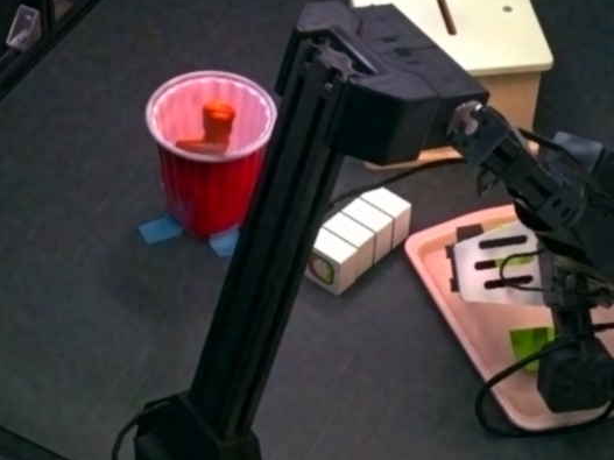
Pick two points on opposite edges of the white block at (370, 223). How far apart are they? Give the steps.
Physical size ≈ 5.0 cm
Edge pixels: (356, 199), (388, 251)
Size in the image = √((388 − 356)² + (251 − 199)²) = 61 px
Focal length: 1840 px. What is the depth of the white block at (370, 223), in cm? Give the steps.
Distance = focal length × physical size ÷ size in the image = 1840 × 5.0 ÷ 61 = 150.8 cm
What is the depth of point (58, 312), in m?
1.44
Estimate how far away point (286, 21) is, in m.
1.71
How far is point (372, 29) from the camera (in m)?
0.99
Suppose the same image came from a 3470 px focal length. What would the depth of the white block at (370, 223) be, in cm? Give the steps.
Distance = focal length × physical size ÷ size in the image = 3470 × 5.0 ÷ 61 = 284.4 cm
